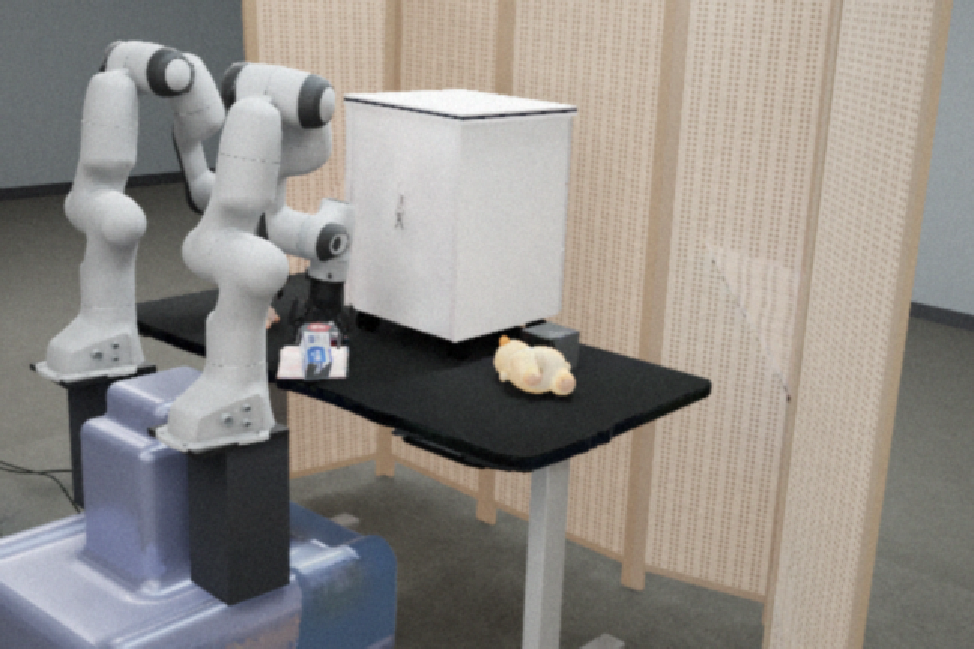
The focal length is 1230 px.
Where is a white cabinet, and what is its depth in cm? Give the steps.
Location: (490, 200)
Endpoints: (460, 89), (460, 360)
Apparent span = 360 - 89 = 271 px
Actual span ~ 68.1 cm
Distance from the camera = focal length * actual span / apparent span = 1230 * 68.1 / 271 = 309.1 cm
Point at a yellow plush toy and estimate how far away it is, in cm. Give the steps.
Location: (538, 365)
Endpoints: (529, 391), (540, 347)
Apparent span = sqrt((540 - 529)**2 + (391 - 347)**2) = 45 px
Actual span ~ 10.3 cm
Distance from the camera = focal length * actual span / apparent span = 1230 * 10.3 / 45 = 281.5 cm
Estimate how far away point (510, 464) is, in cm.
235.7
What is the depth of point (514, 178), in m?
2.88
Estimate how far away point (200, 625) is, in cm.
236.4
